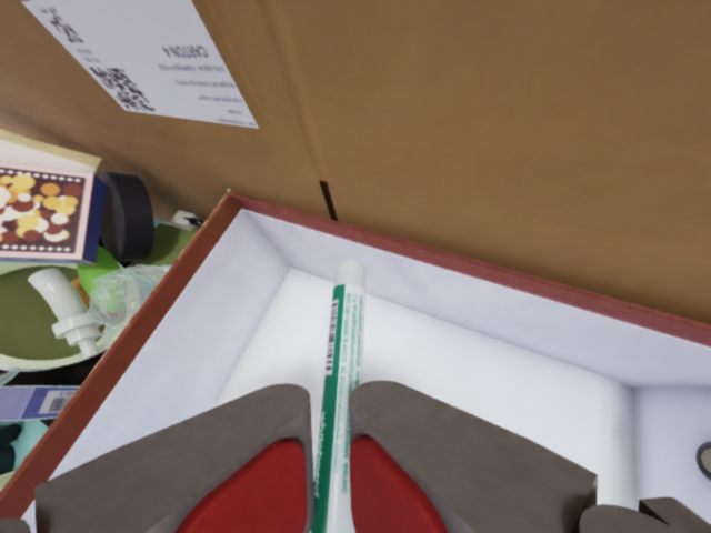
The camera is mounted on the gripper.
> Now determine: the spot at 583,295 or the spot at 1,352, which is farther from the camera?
spot at 1,352
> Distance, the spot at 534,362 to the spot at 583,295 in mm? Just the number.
105
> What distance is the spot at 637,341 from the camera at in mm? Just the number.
120
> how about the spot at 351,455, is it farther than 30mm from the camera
yes
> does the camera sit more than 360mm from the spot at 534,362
no
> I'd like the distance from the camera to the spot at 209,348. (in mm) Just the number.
173
